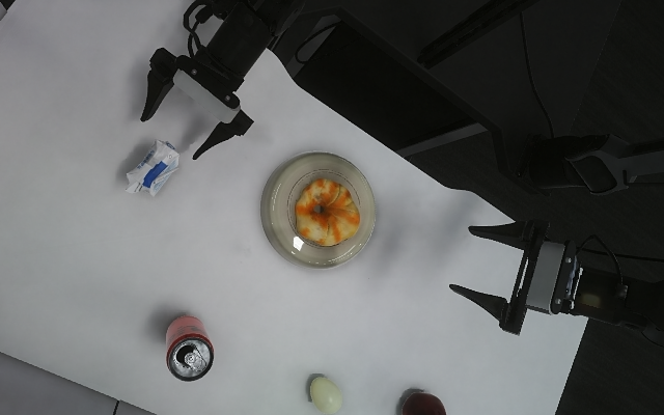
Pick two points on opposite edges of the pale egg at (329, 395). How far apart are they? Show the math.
True size ≈ 5.0 cm
Edge pixels: (311, 395), (342, 395)
Size in pixels = 342 − 311 = 31 px
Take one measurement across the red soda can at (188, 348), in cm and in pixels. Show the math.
True size ≈ 5.8 cm
Edge pixels: (166, 348), (213, 348)
Size in pixels = 213 − 166 = 47 px
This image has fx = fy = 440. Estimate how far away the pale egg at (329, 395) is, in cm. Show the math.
Distance from the camera = focal length × true size ÷ size in pixels = 440 × 5.0 ÷ 31 = 71.0 cm
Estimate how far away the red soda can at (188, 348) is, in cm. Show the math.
Distance from the camera = focal length × true size ÷ size in pixels = 440 × 5.8 ÷ 47 = 54.3 cm
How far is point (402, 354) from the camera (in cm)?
81.1
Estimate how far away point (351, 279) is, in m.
0.784
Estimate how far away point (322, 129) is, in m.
0.779
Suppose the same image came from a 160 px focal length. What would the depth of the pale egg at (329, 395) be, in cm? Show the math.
Distance from the camera = focal length × true size ÷ size in pixels = 160 × 5.0 ÷ 31 = 25.8 cm
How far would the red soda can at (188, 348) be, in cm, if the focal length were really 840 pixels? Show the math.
Distance from the camera = focal length × true size ÷ size in pixels = 840 × 5.8 ÷ 47 = 103.7 cm
